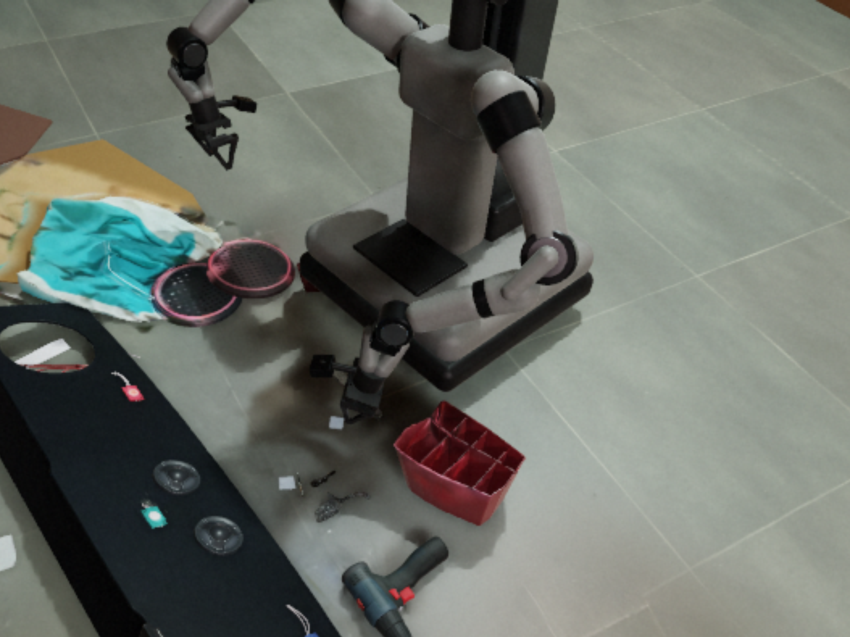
The red plastic bin vs the teal cloth at (x=84, y=283), which is nearer the lens? Reply in plain English.
Answer:
The red plastic bin is the nearer one.
Give your best guess for how wide the red plastic bin is. Measure in m. Reply in plain English.
Answer:
Around 0.2 metres across.
